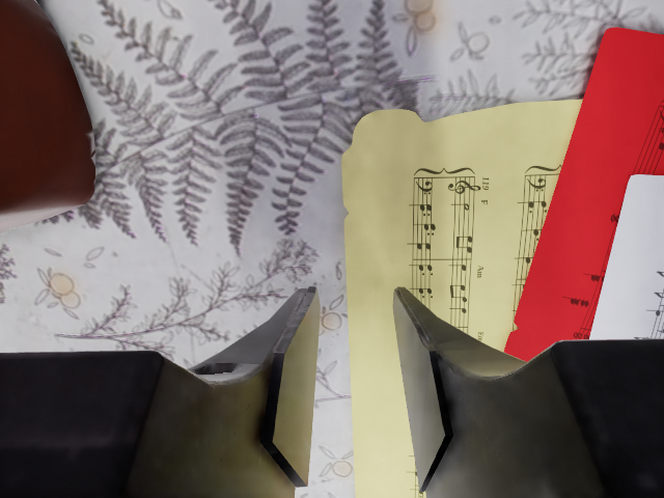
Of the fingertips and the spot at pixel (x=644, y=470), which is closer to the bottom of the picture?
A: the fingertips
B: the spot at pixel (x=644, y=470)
B
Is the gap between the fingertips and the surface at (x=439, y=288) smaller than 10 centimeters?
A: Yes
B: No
A
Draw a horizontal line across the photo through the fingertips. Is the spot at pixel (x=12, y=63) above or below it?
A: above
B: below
A
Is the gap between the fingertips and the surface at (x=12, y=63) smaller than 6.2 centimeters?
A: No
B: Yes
A
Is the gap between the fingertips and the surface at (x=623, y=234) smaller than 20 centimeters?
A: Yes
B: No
A
